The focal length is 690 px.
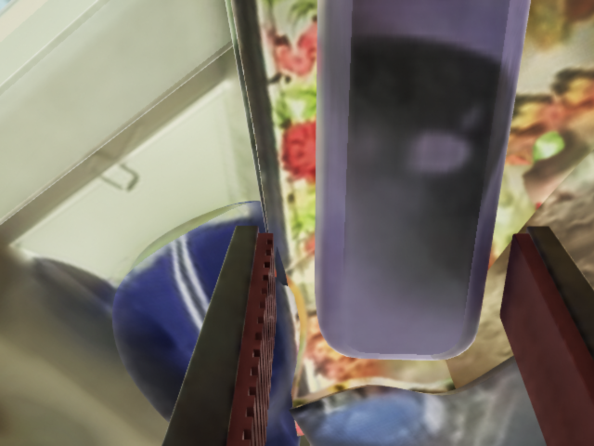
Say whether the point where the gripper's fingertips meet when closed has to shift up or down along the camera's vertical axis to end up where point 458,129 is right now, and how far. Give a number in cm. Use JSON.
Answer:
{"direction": "up", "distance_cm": 2.7}

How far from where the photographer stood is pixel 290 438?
0.645 feet

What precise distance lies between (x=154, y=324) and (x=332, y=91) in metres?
0.086

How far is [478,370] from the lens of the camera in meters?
0.183

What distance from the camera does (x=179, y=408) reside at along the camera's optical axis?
0.096 m

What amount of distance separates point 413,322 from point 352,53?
0.186ft

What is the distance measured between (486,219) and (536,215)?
0.041 metres

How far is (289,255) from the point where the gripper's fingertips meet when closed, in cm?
3.2

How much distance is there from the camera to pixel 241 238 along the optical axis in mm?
134

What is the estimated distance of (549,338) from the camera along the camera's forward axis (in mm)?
115

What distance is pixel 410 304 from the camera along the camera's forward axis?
0.449ft

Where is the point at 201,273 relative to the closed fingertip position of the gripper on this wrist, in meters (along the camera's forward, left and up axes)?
(0.024, 0.042, -0.002)

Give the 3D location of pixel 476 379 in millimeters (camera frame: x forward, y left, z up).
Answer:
(180, -47, -41)

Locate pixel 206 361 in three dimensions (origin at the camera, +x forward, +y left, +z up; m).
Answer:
(0.104, 0.014, -0.021)

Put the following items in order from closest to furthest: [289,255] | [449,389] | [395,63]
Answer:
[395,63]
[289,255]
[449,389]

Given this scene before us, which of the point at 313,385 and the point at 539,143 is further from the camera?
the point at 313,385

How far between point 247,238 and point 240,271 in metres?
0.012

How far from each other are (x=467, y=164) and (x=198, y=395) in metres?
0.061

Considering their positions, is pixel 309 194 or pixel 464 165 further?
pixel 309 194

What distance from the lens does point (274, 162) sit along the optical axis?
0.154 m

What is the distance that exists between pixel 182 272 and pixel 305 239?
3.1cm

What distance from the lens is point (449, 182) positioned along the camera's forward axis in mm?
123

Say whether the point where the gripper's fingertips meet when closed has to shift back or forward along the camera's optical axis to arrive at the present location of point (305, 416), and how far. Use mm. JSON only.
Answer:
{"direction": "forward", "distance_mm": 42}

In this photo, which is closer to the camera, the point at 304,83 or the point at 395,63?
the point at 395,63

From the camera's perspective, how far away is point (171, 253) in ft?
0.567

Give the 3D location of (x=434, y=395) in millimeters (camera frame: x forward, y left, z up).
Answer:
(177, -36, -45)

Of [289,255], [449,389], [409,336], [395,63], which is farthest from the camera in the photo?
[449,389]
